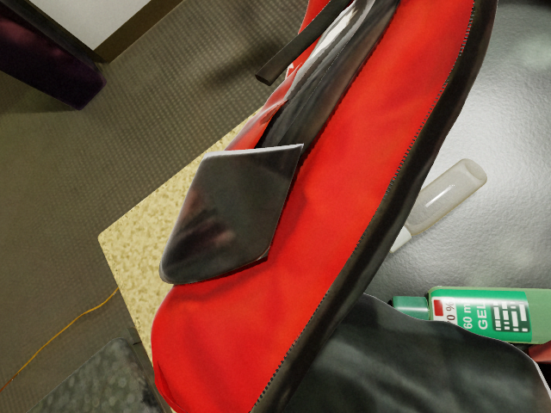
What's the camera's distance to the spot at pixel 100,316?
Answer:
55 inches
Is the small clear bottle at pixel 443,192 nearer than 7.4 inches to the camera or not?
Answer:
no
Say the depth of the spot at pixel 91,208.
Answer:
60 inches
